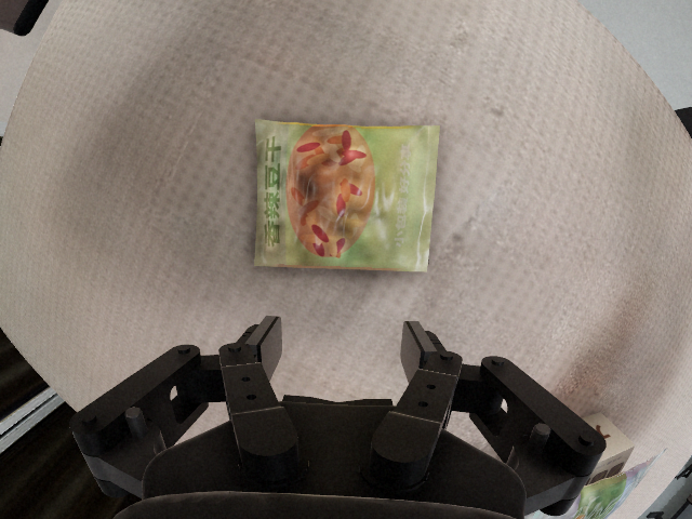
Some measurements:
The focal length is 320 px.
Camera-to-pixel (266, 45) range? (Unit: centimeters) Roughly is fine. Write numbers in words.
Seventeen centimetres
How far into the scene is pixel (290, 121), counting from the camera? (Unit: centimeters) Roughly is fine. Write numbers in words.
Eighteen centimetres
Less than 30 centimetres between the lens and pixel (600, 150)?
Yes
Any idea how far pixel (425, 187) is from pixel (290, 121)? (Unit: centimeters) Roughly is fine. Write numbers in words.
Nine centimetres
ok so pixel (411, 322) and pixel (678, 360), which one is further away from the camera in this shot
Pixel (678, 360)
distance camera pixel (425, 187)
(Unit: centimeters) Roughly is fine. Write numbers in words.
Eighteen centimetres
